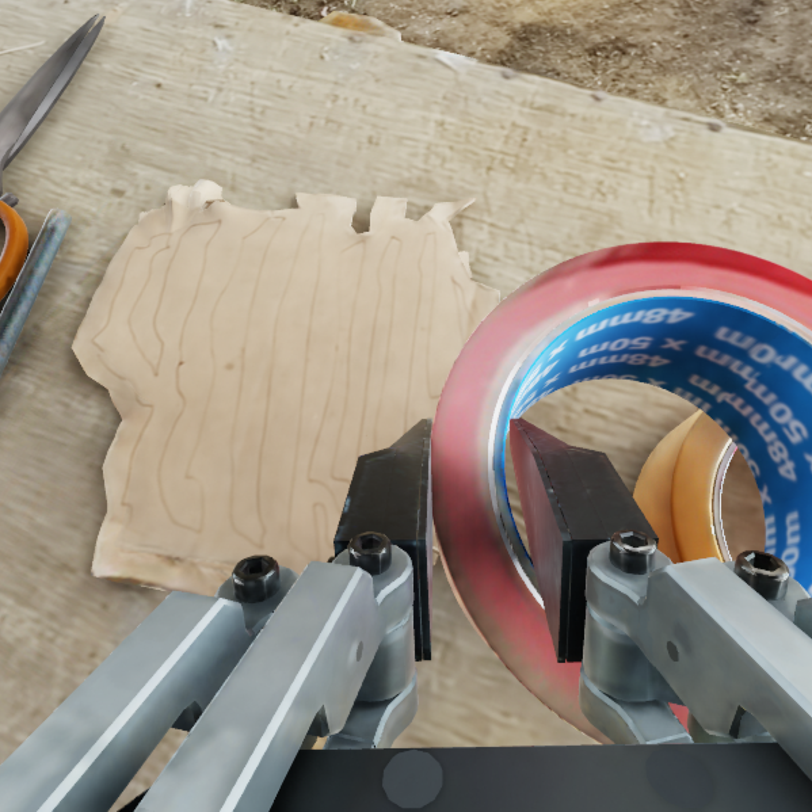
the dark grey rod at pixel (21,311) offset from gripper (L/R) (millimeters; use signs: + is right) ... -185
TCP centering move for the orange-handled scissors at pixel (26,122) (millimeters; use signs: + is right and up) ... (-213, 85)
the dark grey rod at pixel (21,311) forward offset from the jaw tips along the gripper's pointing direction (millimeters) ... 110
